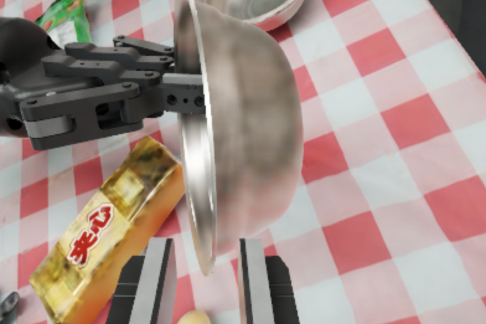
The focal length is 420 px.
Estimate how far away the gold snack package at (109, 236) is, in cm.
35.3
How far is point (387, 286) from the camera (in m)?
0.300
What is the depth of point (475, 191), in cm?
30.2
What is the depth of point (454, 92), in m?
0.337
